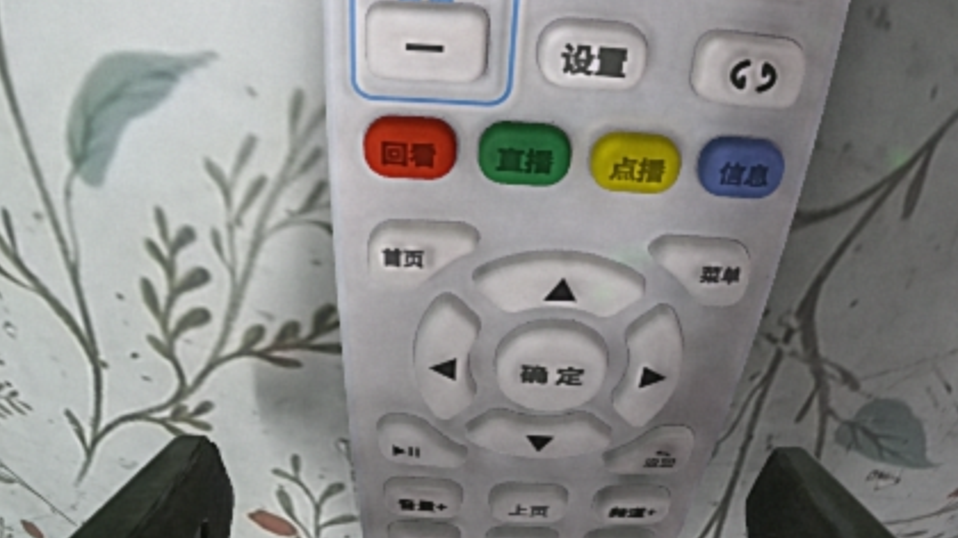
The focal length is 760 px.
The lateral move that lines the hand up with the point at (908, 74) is 2.1 inches to the right.
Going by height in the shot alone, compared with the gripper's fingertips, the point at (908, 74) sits higher.
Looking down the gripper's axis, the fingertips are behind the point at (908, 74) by 0.6 inches.
